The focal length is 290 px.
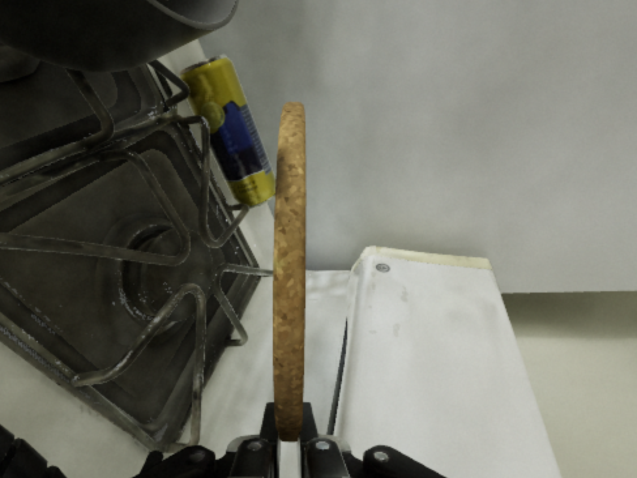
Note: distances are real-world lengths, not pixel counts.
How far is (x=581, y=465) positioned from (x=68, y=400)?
0.537m

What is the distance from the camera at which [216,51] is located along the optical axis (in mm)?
334

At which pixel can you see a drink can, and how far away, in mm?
[230,156], 293 mm

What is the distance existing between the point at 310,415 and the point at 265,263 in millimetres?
297

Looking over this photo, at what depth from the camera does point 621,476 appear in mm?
373

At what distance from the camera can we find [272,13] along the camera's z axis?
0.998 ft

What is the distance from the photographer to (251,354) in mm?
344

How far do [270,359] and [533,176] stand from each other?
1.203 ft

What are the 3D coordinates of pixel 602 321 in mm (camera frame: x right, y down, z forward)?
(436, 130, 516)

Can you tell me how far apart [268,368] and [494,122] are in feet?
1.207

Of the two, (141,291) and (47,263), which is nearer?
(47,263)

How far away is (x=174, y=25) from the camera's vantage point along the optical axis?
12.2 centimetres

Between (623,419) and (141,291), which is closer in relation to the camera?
(141,291)

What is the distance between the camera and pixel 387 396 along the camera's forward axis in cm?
26.0

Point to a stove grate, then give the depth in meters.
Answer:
[111, 152], 0.188 meters

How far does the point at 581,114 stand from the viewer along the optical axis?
0.316m

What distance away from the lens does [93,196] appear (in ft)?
0.676

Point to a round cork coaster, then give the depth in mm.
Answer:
[287,348], 92 mm

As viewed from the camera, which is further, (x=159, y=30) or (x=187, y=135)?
(x=187, y=135)

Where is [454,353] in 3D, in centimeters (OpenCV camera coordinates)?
(12.5, 10.8, 29.5)
